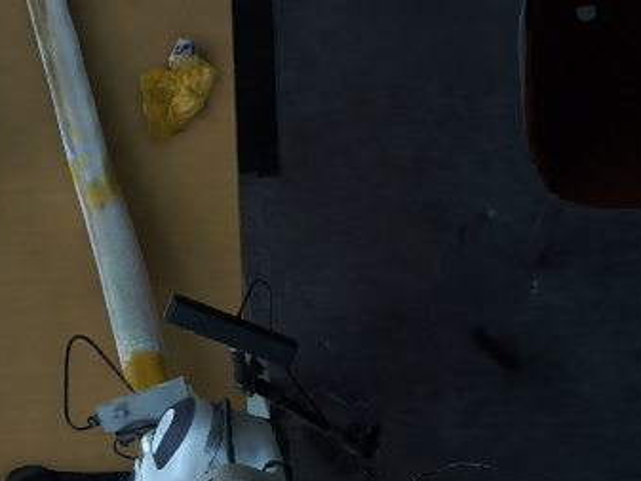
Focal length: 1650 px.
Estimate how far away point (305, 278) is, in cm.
347.2
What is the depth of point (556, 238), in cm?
346.2
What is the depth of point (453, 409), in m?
3.371
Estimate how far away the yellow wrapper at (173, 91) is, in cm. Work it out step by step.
True size ~ 14.0 cm
Edge pixels: (146, 117), (205, 61)
Size in pixels = sqrt((205 - 146)**2 + (117 - 61)**2) = 81 px
Distance = focal length * true size / size in pixels = 1650 * 14.0 / 81 = 285.2 cm
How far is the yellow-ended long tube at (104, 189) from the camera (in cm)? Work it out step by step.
True size ~ 6.9 cm
Edge pixels: (78, 197), (119, 186)
Size in pixels = sqrt((119 - 78)**2 + (197 - 186)**2) = 42 px
Distance = focal length * true size / size in pixels = 1650 * 6.9 / 42 = 271.1 cm
